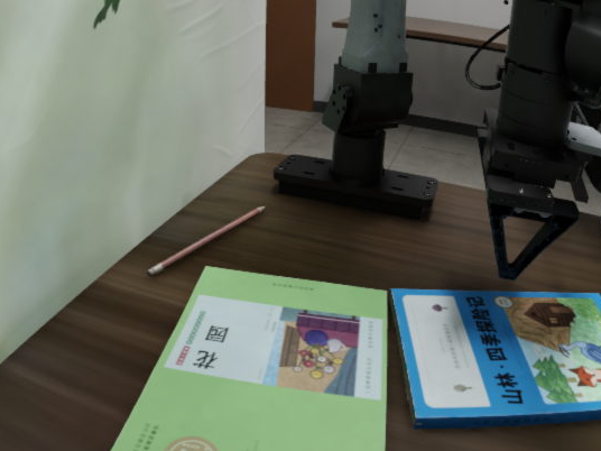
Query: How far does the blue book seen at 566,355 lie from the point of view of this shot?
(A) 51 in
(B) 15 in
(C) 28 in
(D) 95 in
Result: (B)
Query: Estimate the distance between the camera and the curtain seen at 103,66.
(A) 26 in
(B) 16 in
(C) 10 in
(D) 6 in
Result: (B)
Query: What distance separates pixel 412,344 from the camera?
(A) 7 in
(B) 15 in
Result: (B)
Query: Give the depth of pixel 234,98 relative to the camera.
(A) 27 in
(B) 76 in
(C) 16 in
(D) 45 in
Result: (A)
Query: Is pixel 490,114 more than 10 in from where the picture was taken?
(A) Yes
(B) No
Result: (A)
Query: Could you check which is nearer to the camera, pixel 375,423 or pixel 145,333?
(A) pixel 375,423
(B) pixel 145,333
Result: (A)
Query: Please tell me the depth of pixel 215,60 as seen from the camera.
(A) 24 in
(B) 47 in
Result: (A)
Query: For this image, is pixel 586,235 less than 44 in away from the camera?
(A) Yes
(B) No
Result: (A)
